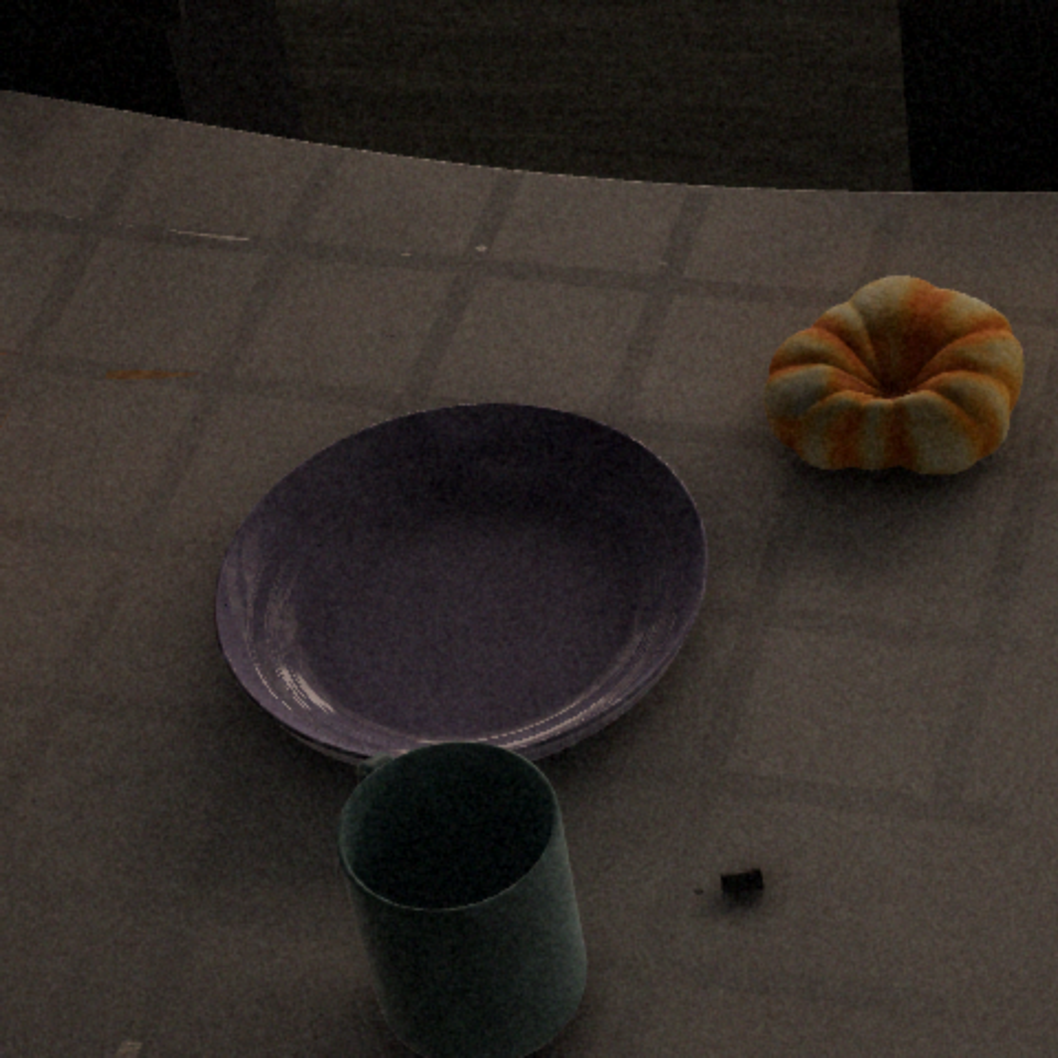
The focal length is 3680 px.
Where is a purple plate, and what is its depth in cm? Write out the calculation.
Pixel: (322, 609)
Edges: (213, 588), (706, 576)
Apparent size = sqrt((706 - 213)^2 + (588 - 576)^2) = 493 px
True size ≈ 19.4 cm
Depth = focal length * true size / apparent size = 3680 * 19.4 / 493 = 144.8 cm
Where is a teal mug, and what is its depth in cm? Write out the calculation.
Pixel: (483, 843)
Edges: (355, 922), (572, 883)
Apparent size = sqrt((572 - 355)^2 + (922 - 883)^2) = 220 px
True size ≈ 7.5 cm
Depth = focal length * true size / apparent size = 3680 * 7.5 / 220 = 125.5 cm
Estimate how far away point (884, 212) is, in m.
1.60
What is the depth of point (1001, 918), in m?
1.32
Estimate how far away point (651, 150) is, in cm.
274.3
